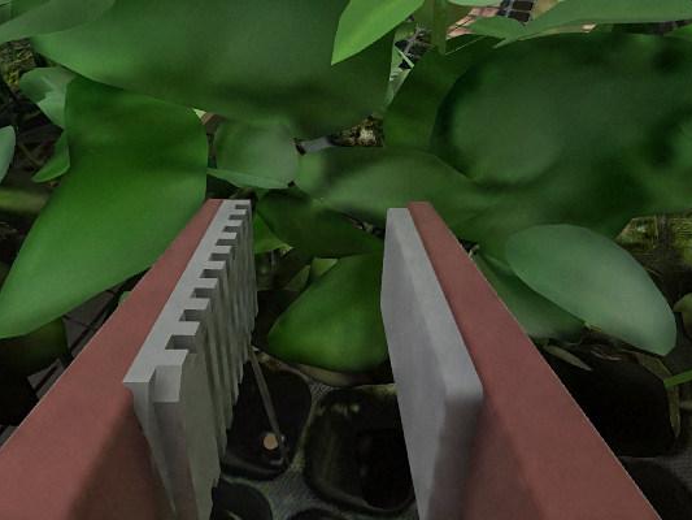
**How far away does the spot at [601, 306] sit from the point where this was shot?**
Approx. 66 millimetres.

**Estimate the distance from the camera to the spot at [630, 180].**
Approx. 94 millimetres.

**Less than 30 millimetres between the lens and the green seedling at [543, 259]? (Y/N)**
N.

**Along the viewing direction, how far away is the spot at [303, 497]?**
Approx. 155 millimetres.

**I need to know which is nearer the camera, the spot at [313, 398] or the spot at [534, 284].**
The spot at [534, 284].

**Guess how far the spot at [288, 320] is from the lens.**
Approx. 111 millimetres.

